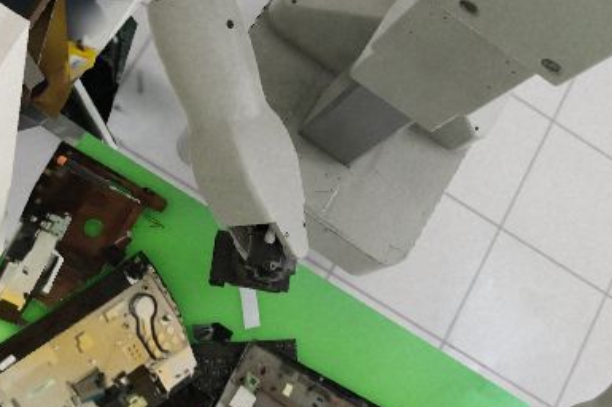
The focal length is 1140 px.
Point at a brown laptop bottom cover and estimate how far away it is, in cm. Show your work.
Location: (32, 272)
Endpoints: (40, 305), (114, 171)
Apparent size = √((114 - 40)² + (305 - 171)²) = 153 px
True size ≈ 20.9 cm
Depth = focal length × true size / apparent size = 1140 × 20.9 / 153 = 155.7 cm
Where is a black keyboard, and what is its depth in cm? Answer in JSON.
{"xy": [212, 382], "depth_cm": 157.2}
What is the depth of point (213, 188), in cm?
131.0
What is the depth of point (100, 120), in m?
2.158
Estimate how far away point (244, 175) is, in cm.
126.8
